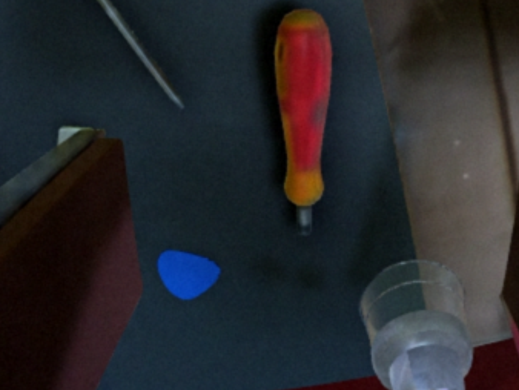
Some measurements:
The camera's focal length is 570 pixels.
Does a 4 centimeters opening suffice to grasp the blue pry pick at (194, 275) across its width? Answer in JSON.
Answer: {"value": true}
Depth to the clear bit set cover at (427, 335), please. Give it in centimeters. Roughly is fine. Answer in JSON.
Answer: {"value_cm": 22}
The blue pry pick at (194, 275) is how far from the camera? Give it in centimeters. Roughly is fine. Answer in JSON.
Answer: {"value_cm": 26}
